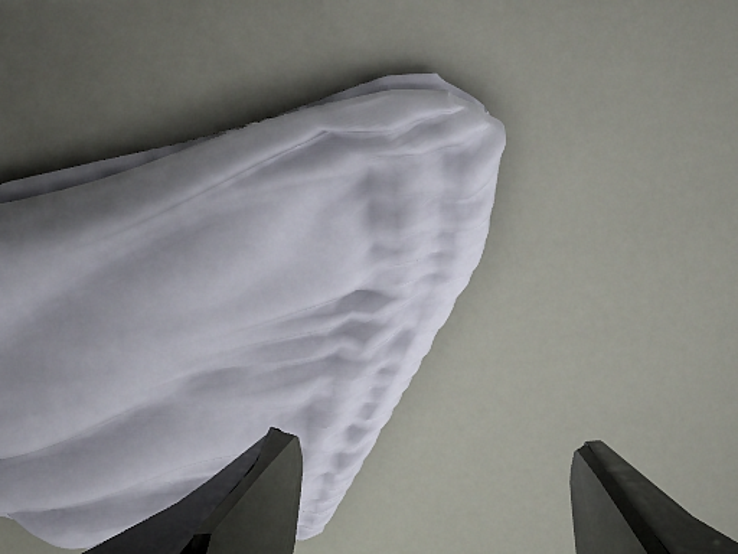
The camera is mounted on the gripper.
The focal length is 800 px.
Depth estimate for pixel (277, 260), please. 189 mm
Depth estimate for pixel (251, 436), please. 229 mm
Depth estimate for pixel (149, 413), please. 225 mm
